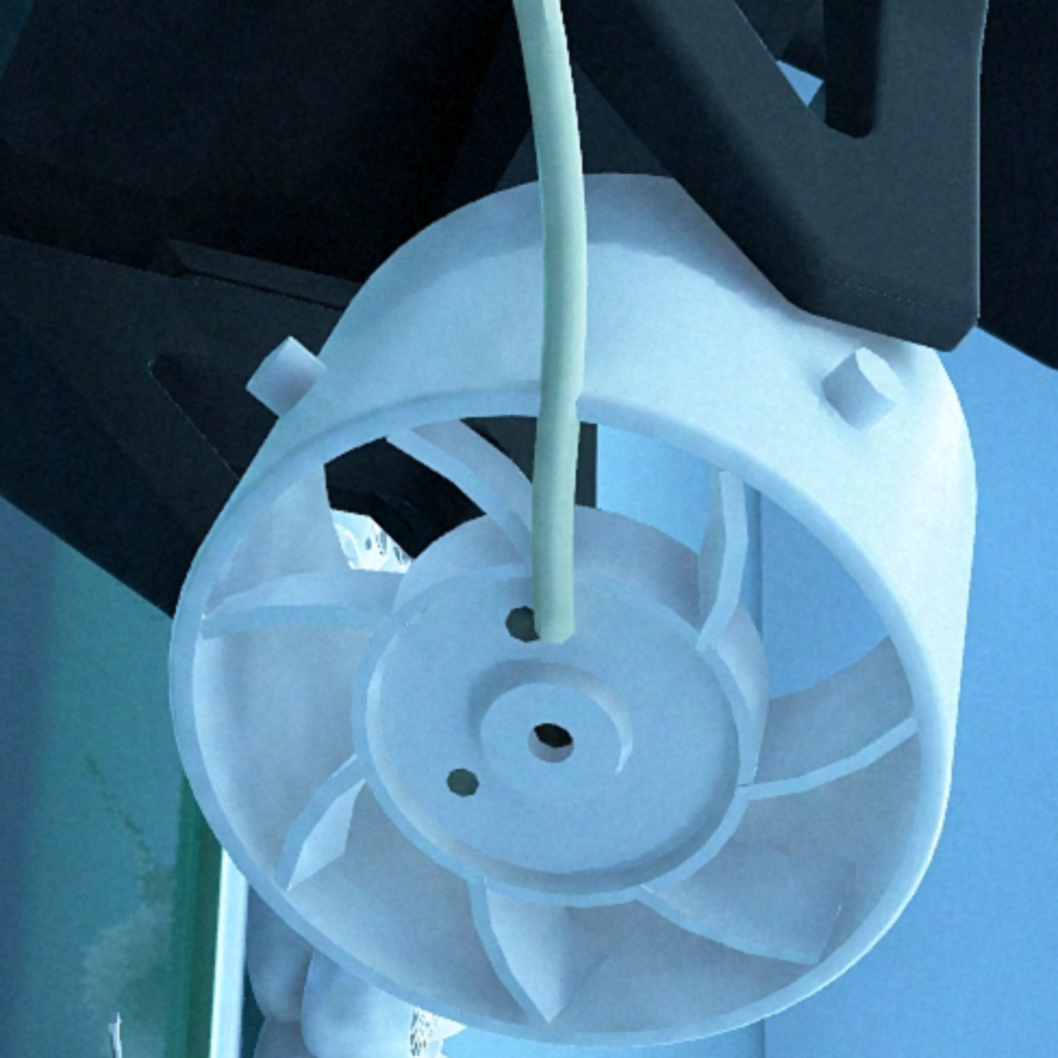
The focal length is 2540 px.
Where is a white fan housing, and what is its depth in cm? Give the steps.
Pixel: (563, 885)
Opposite edges: (271, 352), (955, 715)
Size in pixels = √((955 − 271)² + (715 − 352)²) = 774 px
True size ≈ 4.9 cm
Distance from the camera = focal length × true size ÷ size in pixels = 2540 × 4.9 ÷ 774 = 16.1 cm
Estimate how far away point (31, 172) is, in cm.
25.0
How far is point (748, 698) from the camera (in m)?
0.156
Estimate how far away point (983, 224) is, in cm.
28.7
